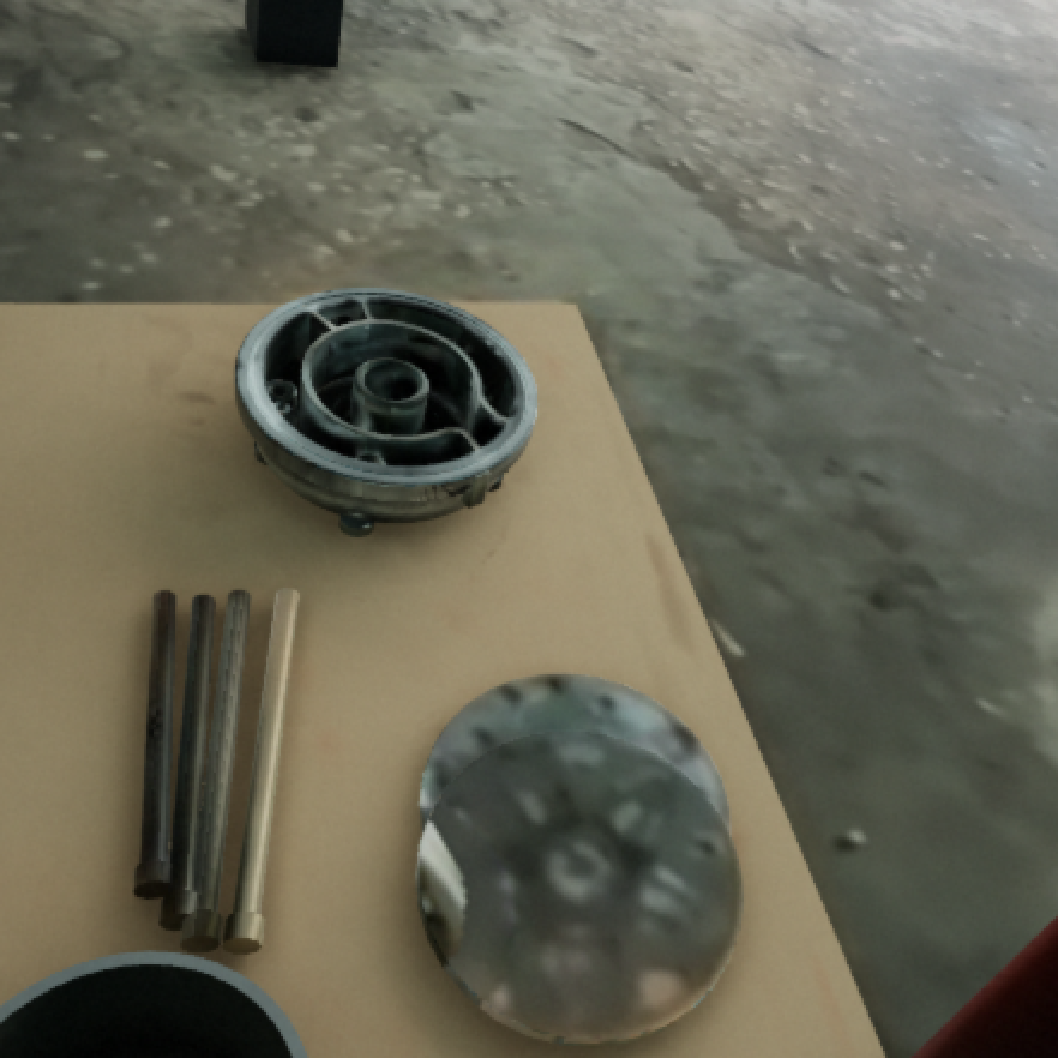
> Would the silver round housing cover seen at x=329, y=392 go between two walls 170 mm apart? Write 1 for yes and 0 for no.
1
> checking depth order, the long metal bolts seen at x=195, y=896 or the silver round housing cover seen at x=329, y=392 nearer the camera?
the long metal bolts
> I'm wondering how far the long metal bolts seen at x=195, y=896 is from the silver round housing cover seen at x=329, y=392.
approx. 205 mm
